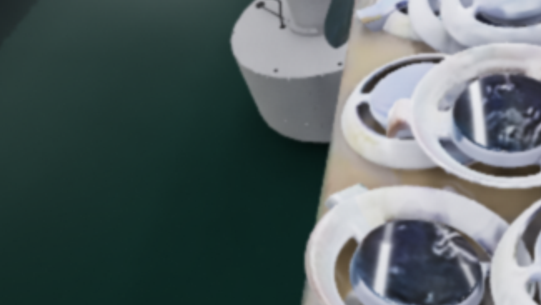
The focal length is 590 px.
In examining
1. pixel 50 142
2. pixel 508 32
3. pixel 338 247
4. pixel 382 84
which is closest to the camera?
pixel 338 247

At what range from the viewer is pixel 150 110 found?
197.8 centimetres

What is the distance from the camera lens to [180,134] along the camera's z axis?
1.839m

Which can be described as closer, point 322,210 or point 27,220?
point 322,210

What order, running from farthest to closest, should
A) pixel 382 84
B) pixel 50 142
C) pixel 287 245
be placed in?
1. pixel 50 142
2. pixel 287 245
3. pixel 382 84

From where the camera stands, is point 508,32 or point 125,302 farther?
point 125,302

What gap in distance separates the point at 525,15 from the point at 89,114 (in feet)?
6.017

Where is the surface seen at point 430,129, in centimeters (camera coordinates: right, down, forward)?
(11.4, -1.7, 41.0)

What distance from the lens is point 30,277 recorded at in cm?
161.6

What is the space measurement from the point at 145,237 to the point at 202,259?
200 mm

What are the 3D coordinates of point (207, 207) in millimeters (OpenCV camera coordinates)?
(-164, 145, 1581)

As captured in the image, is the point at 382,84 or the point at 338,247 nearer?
the point at 338,247

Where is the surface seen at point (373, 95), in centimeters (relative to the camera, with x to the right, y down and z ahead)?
(8.6, -4.7, 47.9)

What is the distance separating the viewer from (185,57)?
2.144 meters

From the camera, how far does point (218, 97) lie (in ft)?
6.263

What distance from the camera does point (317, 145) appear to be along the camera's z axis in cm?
160.6

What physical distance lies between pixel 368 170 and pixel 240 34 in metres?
1.186

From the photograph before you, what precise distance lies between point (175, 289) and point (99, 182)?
1.724ft

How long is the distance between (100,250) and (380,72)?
1250mm

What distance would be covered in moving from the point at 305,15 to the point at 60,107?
1.116 metres

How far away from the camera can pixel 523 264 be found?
34.0 cm

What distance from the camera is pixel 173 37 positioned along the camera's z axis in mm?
2272

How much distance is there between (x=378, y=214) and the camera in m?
0.396
